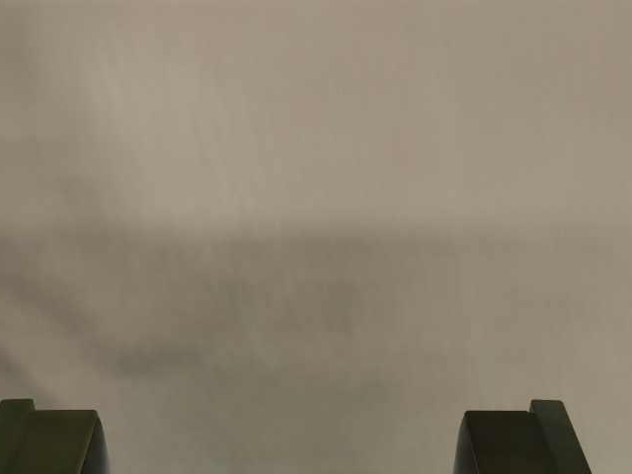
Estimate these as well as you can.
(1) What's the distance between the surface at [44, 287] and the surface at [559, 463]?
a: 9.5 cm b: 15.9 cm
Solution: b
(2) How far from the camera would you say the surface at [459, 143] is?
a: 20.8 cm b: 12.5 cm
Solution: a
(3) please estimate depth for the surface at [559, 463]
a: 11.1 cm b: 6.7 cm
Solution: a
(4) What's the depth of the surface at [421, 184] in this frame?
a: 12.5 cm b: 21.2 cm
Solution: b
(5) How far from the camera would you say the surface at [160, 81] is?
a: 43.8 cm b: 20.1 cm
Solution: b
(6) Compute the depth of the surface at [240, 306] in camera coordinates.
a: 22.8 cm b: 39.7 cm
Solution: a
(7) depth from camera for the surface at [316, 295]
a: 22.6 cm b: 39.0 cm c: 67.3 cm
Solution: a
